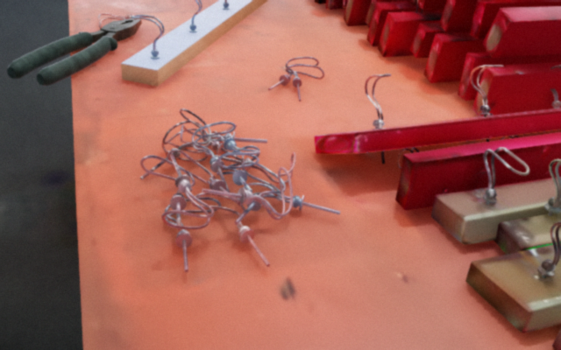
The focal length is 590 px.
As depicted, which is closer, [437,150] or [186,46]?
[437,150]

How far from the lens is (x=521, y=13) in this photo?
0.46 m

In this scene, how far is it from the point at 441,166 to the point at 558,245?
0.08m

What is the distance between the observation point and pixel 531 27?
458mm

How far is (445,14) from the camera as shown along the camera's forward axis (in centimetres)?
52.0

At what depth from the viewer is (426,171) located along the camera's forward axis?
348 mm

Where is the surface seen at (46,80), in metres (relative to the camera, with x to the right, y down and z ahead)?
(-0.188, -0.076, 0.474)

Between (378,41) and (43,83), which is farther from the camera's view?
(378,41)

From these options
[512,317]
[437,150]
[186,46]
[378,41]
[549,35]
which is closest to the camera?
[512,317]

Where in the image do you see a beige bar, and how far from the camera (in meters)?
(527, 200), 0.351 meters

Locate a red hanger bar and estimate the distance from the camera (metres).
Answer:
(450, 134), 0.389 metres

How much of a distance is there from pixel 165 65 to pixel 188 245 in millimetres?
229

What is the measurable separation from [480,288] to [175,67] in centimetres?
33.1

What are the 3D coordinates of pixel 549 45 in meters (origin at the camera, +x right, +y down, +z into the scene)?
(0.219, -0.105, 0.480)

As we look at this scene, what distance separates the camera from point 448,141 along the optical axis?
388mm

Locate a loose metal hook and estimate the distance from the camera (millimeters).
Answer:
(244, 232), 318 millimeters

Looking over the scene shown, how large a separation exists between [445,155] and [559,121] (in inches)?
4.80

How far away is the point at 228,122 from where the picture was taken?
0.39m

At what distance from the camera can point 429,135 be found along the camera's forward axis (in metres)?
0.38

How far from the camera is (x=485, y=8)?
0.48m

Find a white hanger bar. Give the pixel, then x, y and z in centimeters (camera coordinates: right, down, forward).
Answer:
(222,21), at (-6.0, -15.8, 60.7)
